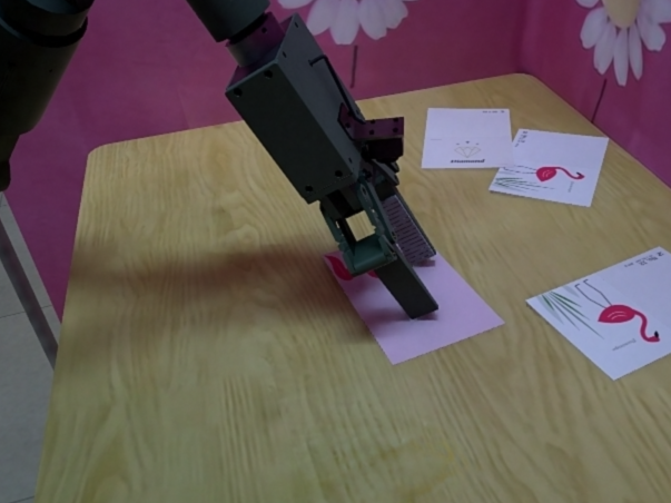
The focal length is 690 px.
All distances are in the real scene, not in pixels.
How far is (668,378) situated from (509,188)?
258 millimetres

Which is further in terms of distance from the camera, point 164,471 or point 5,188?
point 5,188

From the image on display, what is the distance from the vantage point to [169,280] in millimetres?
598

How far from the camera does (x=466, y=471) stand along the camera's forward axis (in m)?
0.418

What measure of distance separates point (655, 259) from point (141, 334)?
42.2cm

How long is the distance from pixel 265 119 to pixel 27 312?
2.373 ft

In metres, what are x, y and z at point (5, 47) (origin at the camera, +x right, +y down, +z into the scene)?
(-0.204, -0.126, 0.425)

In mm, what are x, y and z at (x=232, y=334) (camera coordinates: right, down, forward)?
(-81, 65, 536)

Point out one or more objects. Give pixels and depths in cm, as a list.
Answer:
- white flamingo card (635, 292): 53.5 cm
- white diamond card (447, 128): 78.2 cm

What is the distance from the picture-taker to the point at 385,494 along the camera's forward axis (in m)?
0.409

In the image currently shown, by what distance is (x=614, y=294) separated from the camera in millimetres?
534

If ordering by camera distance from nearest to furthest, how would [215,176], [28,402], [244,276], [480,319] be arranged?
[480,319]
[244,276]
[215,176]
[28,402]

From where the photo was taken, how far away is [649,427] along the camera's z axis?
0.433 m

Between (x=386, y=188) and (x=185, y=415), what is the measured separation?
0.229 meters

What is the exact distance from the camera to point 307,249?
61.8cm

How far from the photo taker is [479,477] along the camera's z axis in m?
0.413

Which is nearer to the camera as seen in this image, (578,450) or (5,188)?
(578,450)

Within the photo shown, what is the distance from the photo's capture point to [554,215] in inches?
24.76
